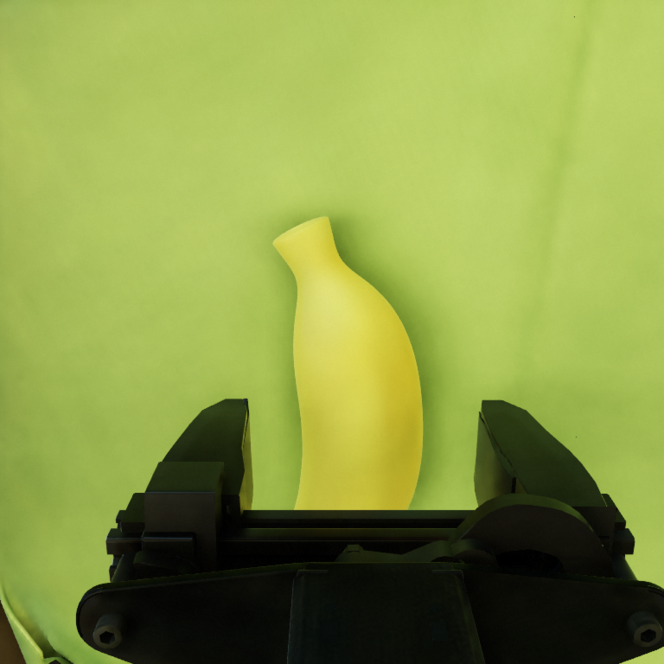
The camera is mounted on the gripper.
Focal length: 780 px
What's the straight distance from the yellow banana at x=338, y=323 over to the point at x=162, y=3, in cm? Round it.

~9 cm

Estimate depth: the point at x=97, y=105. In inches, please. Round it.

Its depth is about 7 in.

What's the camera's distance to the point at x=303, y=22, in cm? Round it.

Estimated at 18 cm.

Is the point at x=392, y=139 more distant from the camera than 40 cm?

Nope.

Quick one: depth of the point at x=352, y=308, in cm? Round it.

About 18 cm.

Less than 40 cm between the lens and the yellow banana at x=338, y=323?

Yep.

